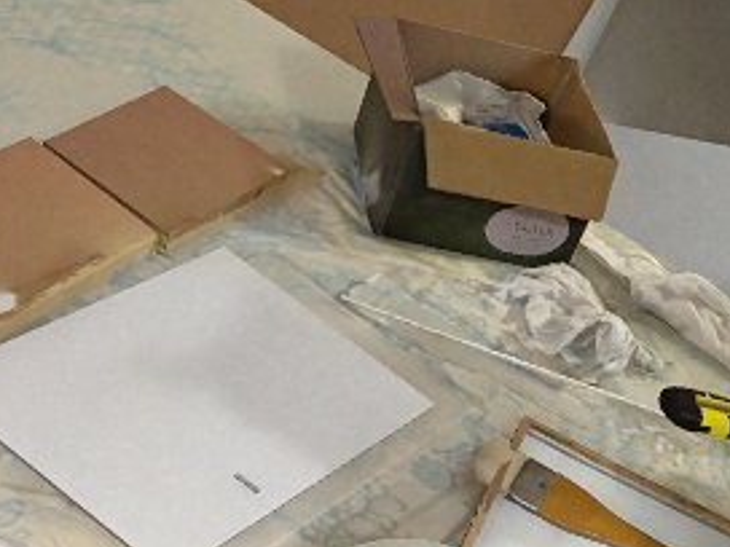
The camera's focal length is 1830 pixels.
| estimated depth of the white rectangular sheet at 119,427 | 4 feet. |
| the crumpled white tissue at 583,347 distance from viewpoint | 4 feet. |
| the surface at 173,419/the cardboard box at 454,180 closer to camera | The surface at 173,419. |
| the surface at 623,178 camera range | 7 feet. |
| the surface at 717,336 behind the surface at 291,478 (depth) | 1 foot. |
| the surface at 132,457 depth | 4 feet. |
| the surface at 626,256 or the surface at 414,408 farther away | The surface at 626,256. |
